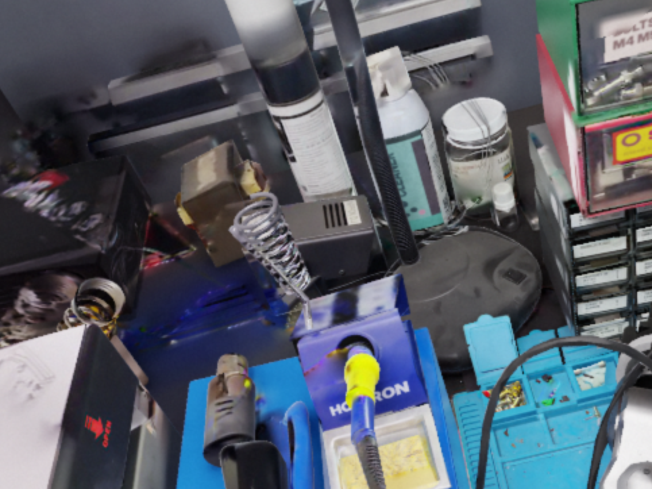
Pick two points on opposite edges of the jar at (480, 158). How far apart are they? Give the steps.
Real size ~ 13.4 cm
Edges: (471, 98), (489, 218)
Size in the image = sqrt((489 - 471)**2 + (218 - 98)**2) = 121 px
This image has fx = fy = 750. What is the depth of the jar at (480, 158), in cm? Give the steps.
Distance = focal length * real size / size in the image = 750 * 13.4 / 121 = 83.1 cm
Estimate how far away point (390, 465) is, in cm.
47.4
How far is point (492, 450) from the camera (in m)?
0.64
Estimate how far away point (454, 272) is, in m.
0.76
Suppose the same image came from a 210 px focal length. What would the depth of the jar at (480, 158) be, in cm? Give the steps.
Distance = focal length * real size / size in the image = 210 * 13.4 / 121 = 23.3 cm
